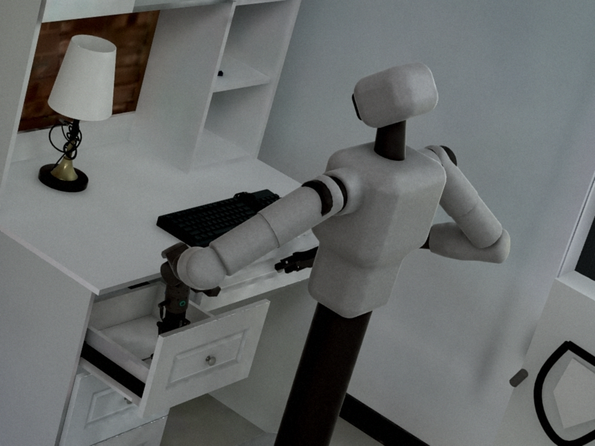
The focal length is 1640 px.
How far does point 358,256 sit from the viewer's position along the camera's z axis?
366.2cm

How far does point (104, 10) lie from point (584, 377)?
167.3 centimetres

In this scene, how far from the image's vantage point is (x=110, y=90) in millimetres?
4082

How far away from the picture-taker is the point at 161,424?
4.222 m

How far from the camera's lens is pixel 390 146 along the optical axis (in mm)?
3676

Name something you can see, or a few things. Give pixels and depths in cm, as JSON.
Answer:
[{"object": "table lamp", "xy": [95, 75], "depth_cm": 402.7}]

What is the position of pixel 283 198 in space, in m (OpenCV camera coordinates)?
(-0.029, -0.053, 3.533)

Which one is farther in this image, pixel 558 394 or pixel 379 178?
pixel 558 394

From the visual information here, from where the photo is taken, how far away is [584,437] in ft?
14.804

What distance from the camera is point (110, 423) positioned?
402.6cm

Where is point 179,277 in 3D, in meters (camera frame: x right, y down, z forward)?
(-0.259, 0.121, 3.622)

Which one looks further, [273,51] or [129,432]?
[273,51]

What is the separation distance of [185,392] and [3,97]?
31.69 inches

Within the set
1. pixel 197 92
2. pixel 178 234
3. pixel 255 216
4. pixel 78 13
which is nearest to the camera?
pixel 255 216

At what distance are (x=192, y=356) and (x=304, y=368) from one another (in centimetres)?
28.6

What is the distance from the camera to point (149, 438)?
4205 mm

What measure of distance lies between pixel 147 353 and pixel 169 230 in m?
0.326

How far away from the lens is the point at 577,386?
4516 mm
